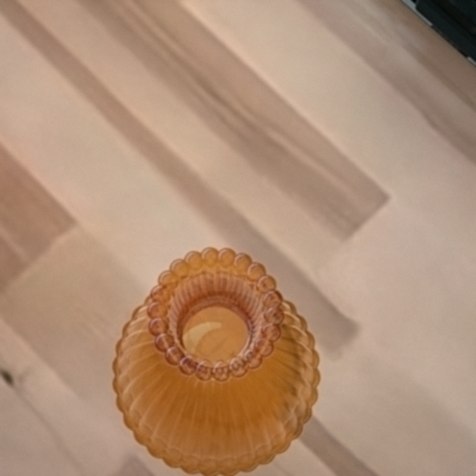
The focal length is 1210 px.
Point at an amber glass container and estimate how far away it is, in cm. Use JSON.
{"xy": [230, 346], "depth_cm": 35.1}
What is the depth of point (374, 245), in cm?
43.0
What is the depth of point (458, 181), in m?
0.438
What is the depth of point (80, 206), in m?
0.433
